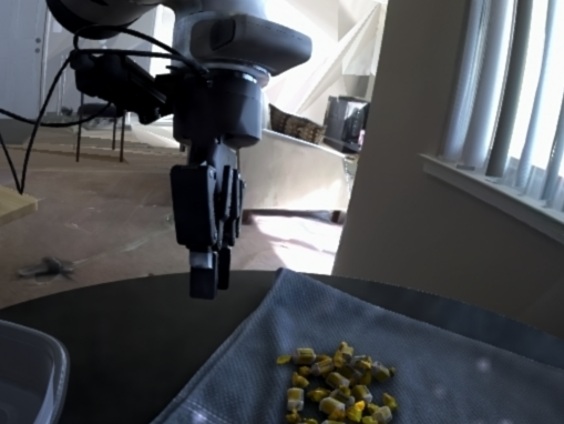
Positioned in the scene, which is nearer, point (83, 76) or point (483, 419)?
point (83, 76)

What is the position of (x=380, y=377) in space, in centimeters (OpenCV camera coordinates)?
(10.5, 17.2, 38.8)

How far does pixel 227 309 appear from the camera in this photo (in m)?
0.482

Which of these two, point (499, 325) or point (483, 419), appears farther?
point (499, 325)

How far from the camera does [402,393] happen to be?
37.9 centimetres

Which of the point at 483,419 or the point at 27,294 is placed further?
the point at 27,294

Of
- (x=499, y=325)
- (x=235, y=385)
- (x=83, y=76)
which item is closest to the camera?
(x=83, y=76)

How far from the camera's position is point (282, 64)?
294 mm

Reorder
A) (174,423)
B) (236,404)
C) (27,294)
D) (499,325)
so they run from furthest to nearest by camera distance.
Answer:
(27,294) → (499,325) → (236,404) → (174,423)

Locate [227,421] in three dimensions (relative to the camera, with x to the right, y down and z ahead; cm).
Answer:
(-4.4, 18.2, 31.6)

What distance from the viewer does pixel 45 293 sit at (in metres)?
1.512

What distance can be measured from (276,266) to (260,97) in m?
1.884

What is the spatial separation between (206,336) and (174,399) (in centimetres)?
10.5

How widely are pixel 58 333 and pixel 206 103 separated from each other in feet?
0.939

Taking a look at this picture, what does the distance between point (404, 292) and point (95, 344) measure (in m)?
0.449

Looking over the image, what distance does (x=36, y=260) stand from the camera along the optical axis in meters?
1.724

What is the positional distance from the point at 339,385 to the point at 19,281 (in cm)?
171.7

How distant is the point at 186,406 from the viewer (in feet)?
1.045

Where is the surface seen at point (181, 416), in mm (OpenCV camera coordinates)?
(-83, 175, 305)

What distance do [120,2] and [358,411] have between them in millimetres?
397

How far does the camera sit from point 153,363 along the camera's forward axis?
366 mm

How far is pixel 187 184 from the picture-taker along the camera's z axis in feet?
0.870

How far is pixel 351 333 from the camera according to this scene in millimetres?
474
